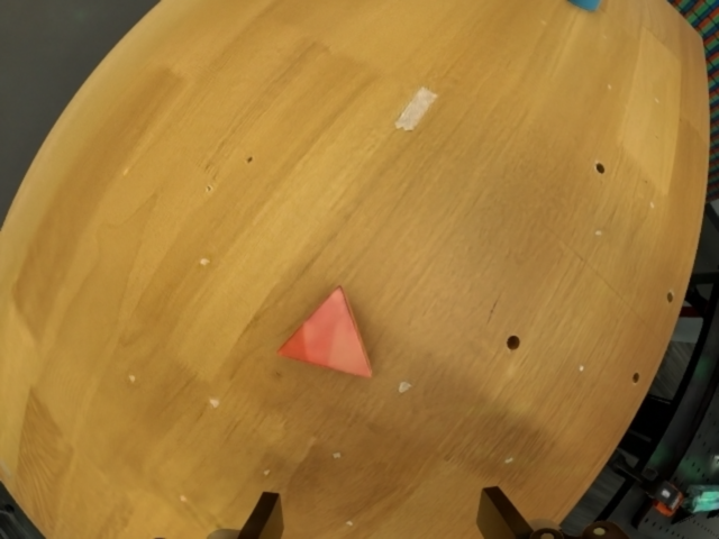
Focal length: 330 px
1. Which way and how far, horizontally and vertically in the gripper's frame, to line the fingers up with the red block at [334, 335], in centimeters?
left: 2.1, up: 7.5
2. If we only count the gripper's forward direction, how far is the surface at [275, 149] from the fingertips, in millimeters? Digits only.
63
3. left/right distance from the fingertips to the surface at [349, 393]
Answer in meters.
left: 0.015
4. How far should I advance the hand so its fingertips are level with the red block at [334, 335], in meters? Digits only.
0.023
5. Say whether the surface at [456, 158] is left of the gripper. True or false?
false
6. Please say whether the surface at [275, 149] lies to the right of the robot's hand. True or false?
false
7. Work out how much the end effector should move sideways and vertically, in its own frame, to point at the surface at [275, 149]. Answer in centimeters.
left: 6.5, up: 18.9
